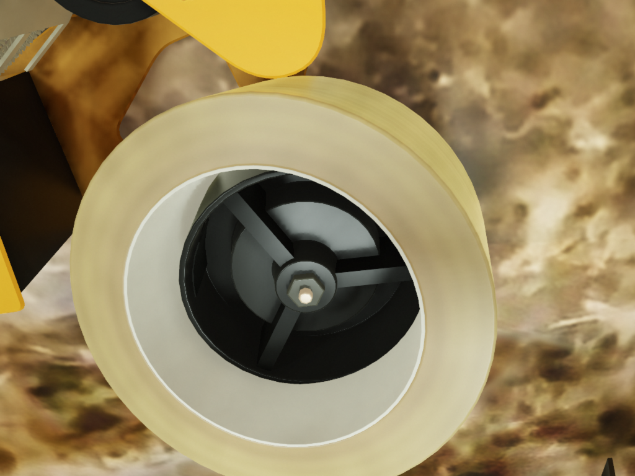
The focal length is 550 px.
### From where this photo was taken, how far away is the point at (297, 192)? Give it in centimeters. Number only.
16.3

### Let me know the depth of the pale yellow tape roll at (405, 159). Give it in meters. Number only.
0.117

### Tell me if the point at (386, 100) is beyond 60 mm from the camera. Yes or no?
yes

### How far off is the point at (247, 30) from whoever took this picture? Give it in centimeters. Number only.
11.9

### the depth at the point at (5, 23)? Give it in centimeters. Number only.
13.4

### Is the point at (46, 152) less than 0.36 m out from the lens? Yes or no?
yes

